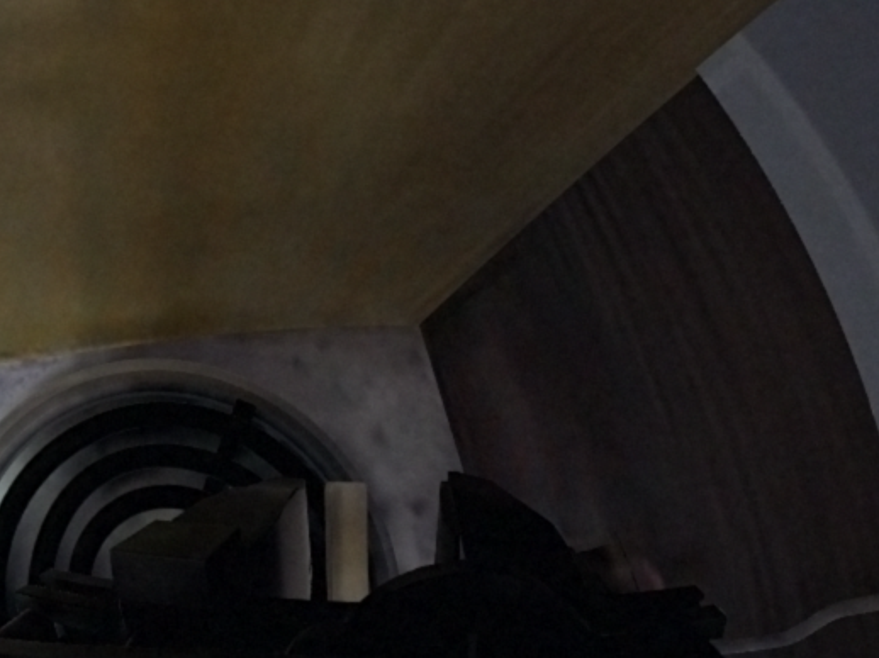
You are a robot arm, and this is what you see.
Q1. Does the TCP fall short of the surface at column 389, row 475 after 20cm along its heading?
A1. No.

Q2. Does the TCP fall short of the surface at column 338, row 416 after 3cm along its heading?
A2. Yes.

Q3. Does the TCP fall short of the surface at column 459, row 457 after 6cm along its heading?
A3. Yes.

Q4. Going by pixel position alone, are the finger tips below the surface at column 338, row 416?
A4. Yes.

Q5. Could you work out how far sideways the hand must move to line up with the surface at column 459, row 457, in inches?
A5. 0.9 to the right

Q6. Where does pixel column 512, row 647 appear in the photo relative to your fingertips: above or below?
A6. Below.

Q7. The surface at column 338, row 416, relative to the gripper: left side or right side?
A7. left

